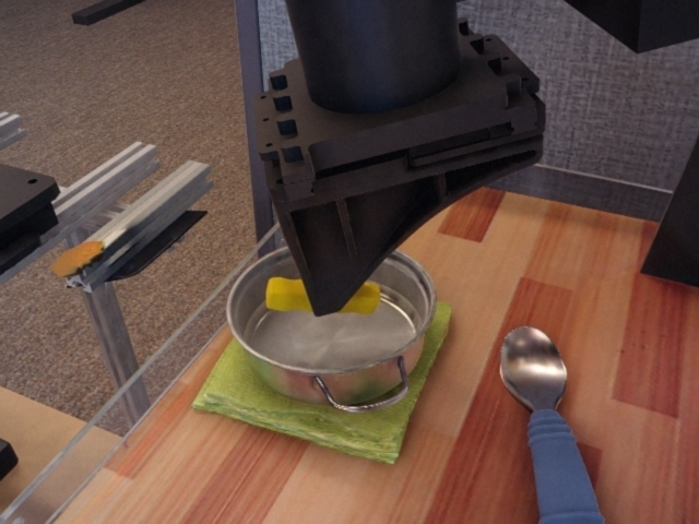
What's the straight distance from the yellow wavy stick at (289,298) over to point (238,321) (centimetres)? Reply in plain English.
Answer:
It's about 3.1 centimetres.
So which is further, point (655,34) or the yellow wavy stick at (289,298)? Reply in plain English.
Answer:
The yellow wavy stick at (289,298), by depth.
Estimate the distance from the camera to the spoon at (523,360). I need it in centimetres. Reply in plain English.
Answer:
Roughly 32.0 centimetres from the viewpoint.
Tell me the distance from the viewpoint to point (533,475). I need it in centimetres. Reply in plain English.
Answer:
Its depth is about 27.3 centimetres.
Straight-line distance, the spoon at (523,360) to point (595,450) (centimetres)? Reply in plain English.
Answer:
Somewhere around 5.4 centimetres.
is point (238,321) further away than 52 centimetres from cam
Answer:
No.
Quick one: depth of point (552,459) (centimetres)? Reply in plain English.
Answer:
Approximately 25.9 centimetres.
